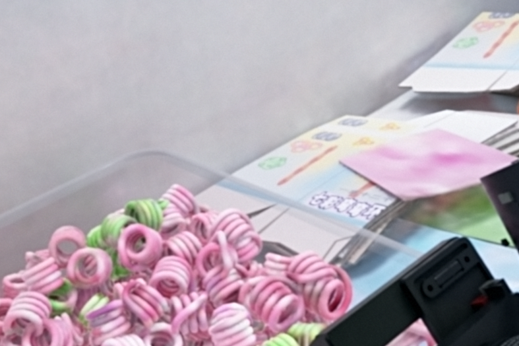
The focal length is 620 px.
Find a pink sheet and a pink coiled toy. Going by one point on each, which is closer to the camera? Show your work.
Pink sheet: pixel (387, 166), depth ≈ 76.7 cm
Pink coiled toy: pixel (146, 262), depth ≈ 59.5 cm
Comparison: 59.5 < 76.7
Closer to the camera: pink coiled toy
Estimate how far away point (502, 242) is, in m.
0.226
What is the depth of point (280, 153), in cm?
89.5
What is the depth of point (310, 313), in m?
0.564
